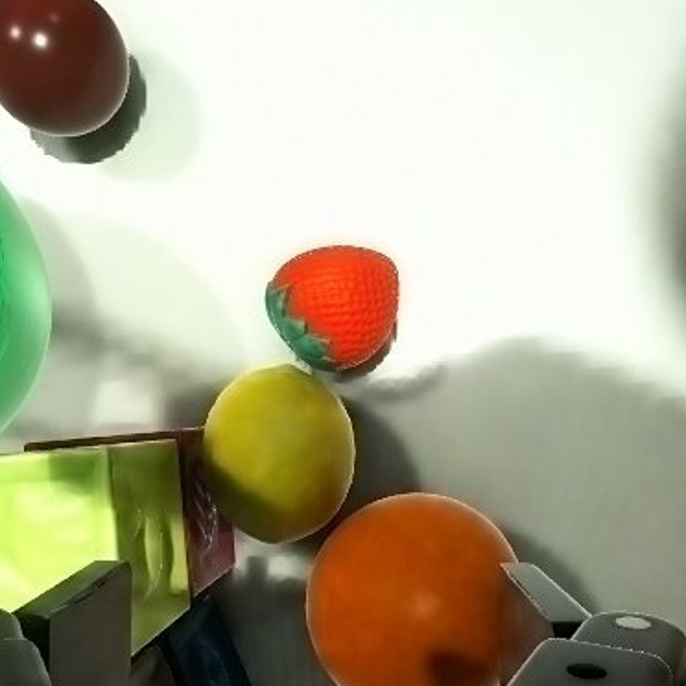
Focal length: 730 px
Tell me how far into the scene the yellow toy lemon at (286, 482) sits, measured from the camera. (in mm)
230 millimetres.

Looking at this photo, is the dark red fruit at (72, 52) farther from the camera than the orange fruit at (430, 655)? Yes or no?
Yes.

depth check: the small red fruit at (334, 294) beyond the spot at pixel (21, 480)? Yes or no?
Yes.

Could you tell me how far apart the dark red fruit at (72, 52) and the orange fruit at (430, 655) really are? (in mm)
227 millimetres.

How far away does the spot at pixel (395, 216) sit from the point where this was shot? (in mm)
287 millimetres.

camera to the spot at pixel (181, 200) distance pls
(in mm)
297 millimetres.

